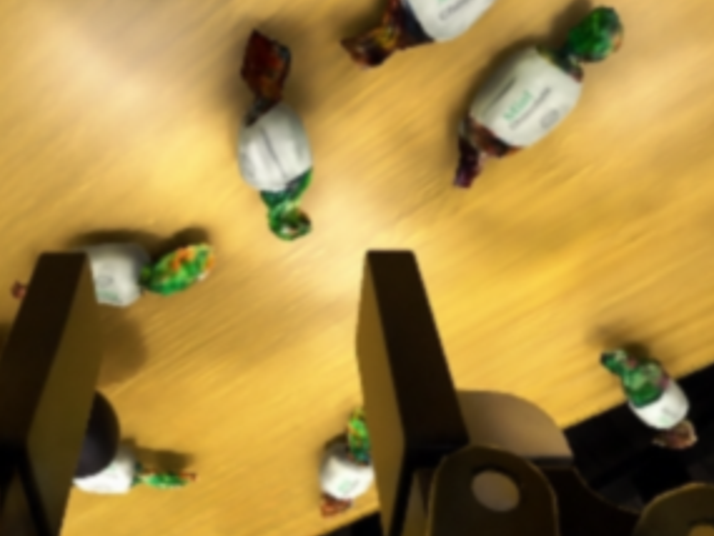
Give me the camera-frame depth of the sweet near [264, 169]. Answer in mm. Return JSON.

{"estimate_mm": 186}

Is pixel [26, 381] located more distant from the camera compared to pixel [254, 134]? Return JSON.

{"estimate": false}

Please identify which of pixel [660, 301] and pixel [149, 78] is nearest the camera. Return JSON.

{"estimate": "pixel [149, 78]"}

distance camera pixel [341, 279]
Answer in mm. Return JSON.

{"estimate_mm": 236}

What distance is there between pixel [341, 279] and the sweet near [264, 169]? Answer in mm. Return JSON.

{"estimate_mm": 61}

